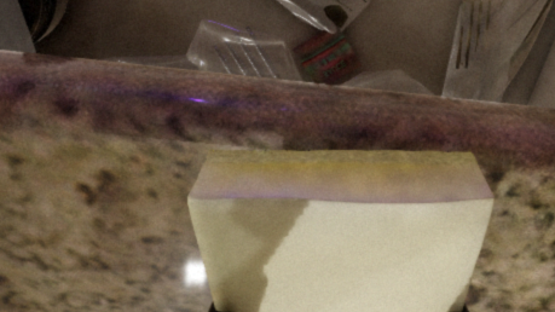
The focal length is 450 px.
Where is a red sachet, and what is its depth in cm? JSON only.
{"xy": [321, 52], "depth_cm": 26.5}
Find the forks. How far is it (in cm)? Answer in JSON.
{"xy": [480, 76], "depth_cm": 27.4}
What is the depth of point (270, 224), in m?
0.104
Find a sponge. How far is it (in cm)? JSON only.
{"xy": [393, 259], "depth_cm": 11.1}
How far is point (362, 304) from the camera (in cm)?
12.1
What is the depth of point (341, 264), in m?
0.112
